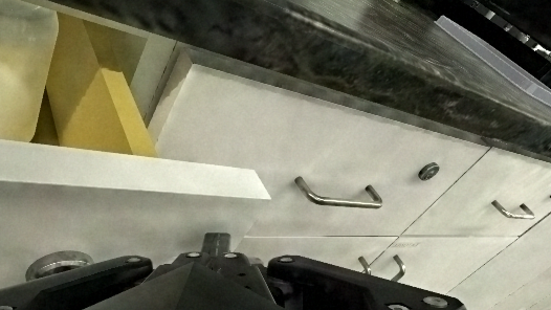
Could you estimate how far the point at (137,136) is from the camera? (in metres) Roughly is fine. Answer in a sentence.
The distance between the lens and the point at (137,136) is 0.21 m.
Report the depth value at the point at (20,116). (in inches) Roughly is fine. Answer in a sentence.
The camera sees the point at (20,116) at a depth of 10 in.
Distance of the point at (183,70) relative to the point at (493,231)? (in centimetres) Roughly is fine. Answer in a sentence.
The distance of the point at (493,231) from the point at (183,70) is about 68 cm.
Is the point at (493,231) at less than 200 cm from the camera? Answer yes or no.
yes
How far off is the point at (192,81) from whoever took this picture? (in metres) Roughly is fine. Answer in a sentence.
The distance between the lens and the point at (192,81) is 0.27 m.
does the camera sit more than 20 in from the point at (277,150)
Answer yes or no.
no
